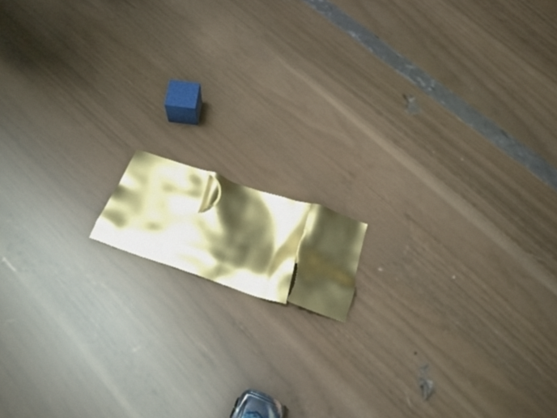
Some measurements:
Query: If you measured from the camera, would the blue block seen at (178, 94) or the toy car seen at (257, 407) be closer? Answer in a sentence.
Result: Of the blue block seen at (178, 94) and the toy car seen at (257, 407), the one in front from the camera's view is the toy car.
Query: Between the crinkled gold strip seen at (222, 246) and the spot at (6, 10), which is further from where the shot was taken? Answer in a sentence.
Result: Between the spot at (6, 10) and the crinkled gold strip seen at (222, 246), the greater distance from the camera belongs to the spot at (6, 10).
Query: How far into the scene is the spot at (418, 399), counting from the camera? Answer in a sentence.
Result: The camera sees the spot at (418, 399) at a depth of 12.9 in.
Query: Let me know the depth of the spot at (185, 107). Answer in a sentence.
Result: Looking through the camera, the spot at (185, 107) is about 14.8 in away.
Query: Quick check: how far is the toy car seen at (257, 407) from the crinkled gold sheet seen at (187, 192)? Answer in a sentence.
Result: The crinkled gold sheet seen at (187, 192) lies at a distance from the toy car seen at (257, 407) of about 6.5 in.
